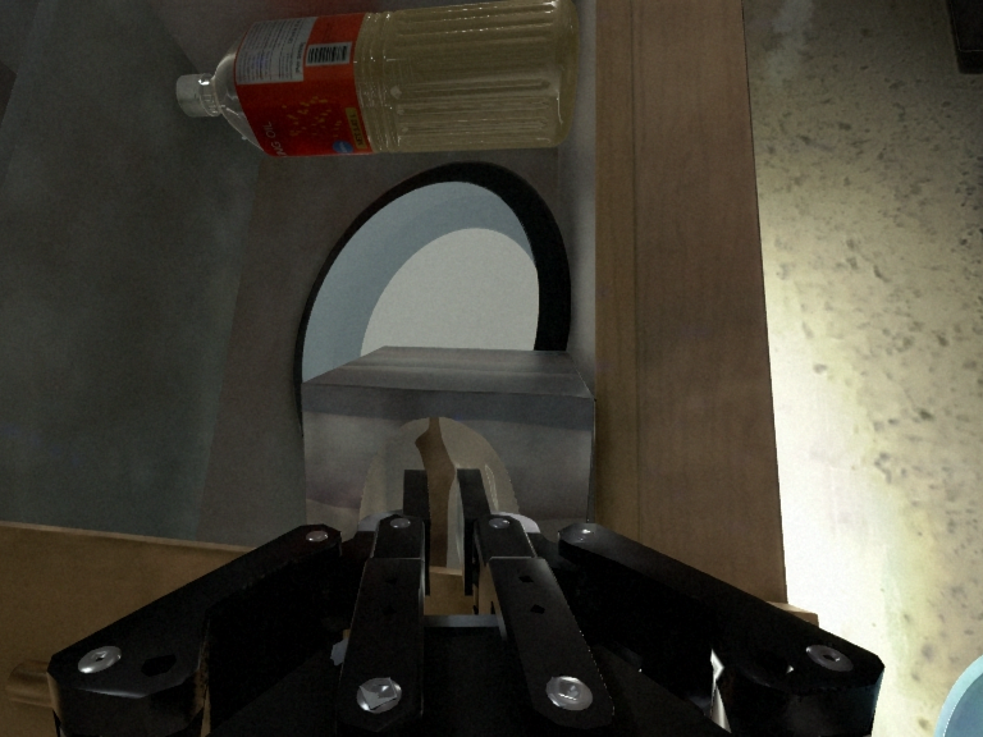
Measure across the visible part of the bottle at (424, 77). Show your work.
Actual span ≈ 28.1 cm
Edges: (199, 86), (578, 71)
Apparent span = √((578 - 199)² + (86 - 71)²) = 379 px
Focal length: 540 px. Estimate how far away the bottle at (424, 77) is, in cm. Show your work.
Distance = focal length × actual span / apparent span = 540 × 28.1 / 379 = 40.0 cm
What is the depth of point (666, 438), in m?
0.21
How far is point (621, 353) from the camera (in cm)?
21.9
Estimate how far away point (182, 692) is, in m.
0.08
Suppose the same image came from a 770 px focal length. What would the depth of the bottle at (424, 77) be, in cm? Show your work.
Distance = focal length × actual span / apparent span = 770 × 28.1 / 379 = 57.1 cm
